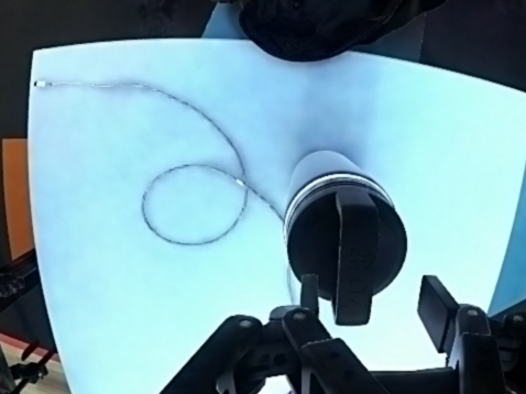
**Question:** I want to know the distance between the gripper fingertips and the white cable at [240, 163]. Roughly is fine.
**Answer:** 30 centimeters

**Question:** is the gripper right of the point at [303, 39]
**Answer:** Yes

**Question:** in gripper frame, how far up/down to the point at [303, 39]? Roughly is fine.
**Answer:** 19 centimeters up

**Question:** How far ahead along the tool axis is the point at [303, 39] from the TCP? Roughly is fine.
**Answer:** 29 centimeters

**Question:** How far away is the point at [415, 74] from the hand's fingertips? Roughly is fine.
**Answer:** 34 centimeters

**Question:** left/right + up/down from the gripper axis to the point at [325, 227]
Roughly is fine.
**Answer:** 2 centimeters to the left and 2 centimeters up

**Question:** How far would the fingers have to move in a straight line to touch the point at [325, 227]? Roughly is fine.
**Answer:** 5 centimeters

